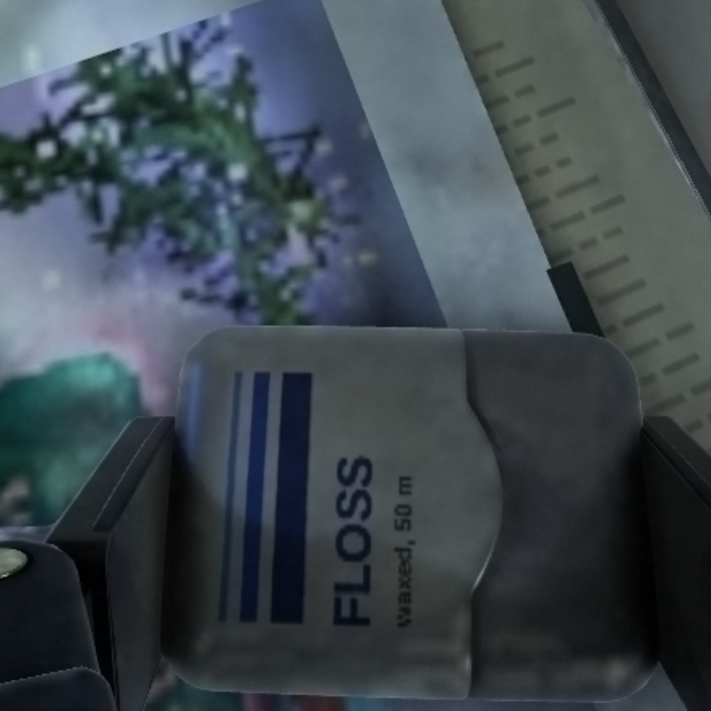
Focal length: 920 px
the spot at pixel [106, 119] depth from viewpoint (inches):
5.7
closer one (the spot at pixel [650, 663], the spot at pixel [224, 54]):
spot at pixel [650, 663]
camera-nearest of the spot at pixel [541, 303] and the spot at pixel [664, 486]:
spot at pixel [664, 486]
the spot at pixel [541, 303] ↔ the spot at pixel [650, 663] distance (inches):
2.3
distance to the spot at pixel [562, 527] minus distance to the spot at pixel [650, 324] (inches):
-2.0
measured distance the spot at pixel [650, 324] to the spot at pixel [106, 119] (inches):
3.7
